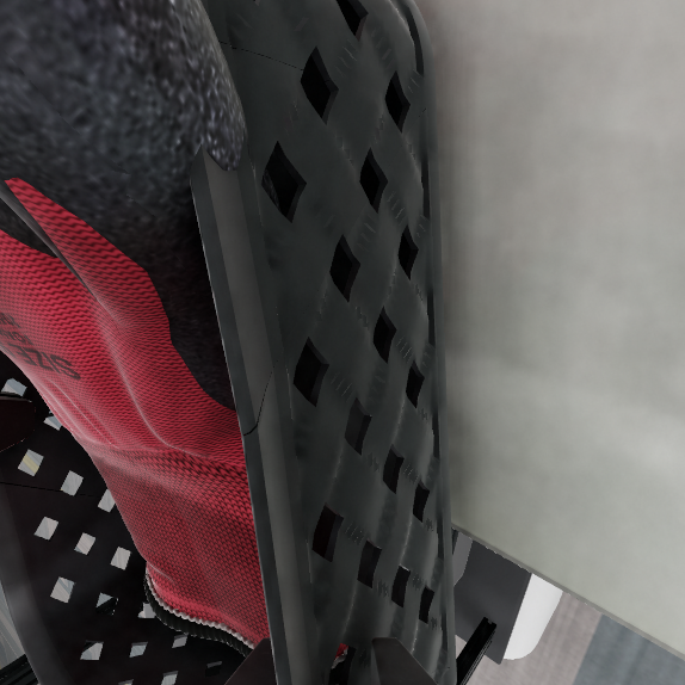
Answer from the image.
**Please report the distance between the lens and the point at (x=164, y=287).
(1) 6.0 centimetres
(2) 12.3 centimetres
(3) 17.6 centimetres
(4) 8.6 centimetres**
(1) 6.0 centimetres

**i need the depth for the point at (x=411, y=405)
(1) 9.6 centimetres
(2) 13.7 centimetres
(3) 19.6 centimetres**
(1) 9.6 centimetres

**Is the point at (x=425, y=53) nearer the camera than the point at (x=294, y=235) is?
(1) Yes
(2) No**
(2) No

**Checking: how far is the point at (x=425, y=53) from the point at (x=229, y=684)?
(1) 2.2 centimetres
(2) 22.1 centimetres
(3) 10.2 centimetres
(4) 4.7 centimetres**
(3) 10.2 centimetres

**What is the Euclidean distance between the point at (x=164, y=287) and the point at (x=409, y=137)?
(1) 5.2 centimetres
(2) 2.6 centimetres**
(1) 5.2 centimetres

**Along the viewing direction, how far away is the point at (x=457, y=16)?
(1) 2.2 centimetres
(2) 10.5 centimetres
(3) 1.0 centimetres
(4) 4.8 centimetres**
(2) 10.5 centimetres

